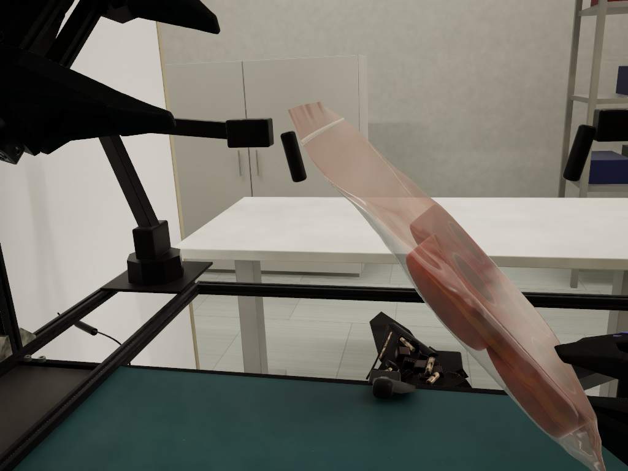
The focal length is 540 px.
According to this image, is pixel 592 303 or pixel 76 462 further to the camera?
pixel 592 303

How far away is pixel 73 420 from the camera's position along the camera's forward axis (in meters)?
0.643

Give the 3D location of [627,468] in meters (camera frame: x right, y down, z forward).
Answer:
(0.306, 0.228, 0.531)

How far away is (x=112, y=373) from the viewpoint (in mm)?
739

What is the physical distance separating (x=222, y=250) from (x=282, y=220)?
0.296 m

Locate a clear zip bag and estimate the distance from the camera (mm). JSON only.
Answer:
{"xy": [418, 221], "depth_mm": 261}

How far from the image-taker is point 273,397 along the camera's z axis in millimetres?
672

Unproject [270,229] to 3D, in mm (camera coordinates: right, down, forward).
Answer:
(-123, -18, 1540)

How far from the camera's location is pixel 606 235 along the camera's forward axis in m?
1.357

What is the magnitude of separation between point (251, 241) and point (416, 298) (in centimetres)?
60.8

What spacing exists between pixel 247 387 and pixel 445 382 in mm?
263

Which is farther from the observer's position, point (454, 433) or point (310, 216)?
point (310, 216)

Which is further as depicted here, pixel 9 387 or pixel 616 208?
pixel 616 208

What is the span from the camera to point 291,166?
3.232ft

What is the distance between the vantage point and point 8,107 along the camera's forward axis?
26.5 centimetres

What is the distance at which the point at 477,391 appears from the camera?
26.26 inches

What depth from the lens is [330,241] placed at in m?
1.404

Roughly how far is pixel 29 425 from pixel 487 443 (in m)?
0.529
